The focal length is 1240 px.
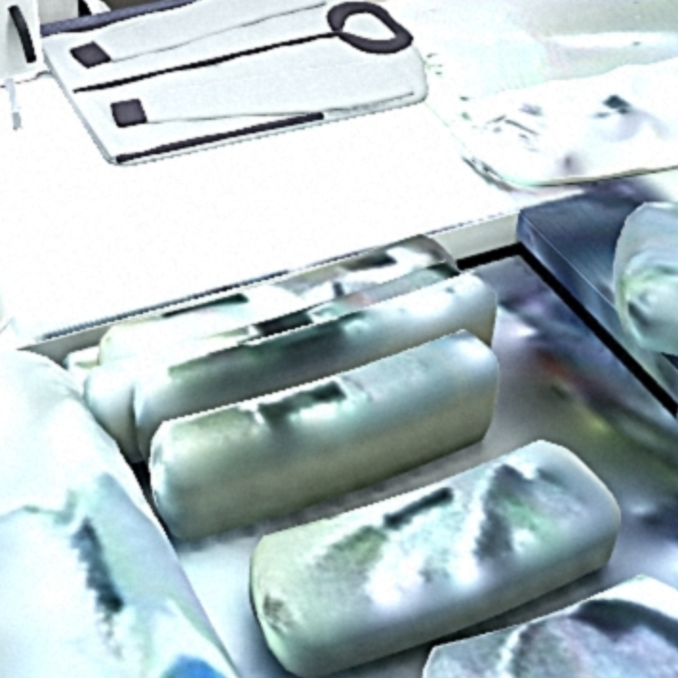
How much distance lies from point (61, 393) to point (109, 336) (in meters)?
0.076

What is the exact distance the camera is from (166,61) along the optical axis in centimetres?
134.6

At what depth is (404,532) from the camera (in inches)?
33.53

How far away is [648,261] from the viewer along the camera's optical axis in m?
1.012

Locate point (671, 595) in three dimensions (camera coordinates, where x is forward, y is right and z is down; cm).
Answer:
(83.4, 22.1, 17.1)

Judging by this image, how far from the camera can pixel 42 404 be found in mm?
925

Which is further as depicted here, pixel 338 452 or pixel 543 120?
pixel 543 120

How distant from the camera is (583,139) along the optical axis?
1.240 meters

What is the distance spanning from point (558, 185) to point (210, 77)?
385mm

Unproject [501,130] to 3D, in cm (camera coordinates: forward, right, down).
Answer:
(124.7, 15.9, -20.3)

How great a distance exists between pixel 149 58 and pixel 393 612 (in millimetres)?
759

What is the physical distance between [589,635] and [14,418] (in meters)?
0.438

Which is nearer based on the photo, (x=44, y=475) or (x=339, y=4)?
(x=44, y=475)

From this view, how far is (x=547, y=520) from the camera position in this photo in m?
0.868

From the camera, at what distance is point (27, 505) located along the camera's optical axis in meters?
0.843

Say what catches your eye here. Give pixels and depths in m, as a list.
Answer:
- grey garment (216, 44): 1.376 m

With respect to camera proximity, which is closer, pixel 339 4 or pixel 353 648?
pixel 353 648

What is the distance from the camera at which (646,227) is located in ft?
3.425
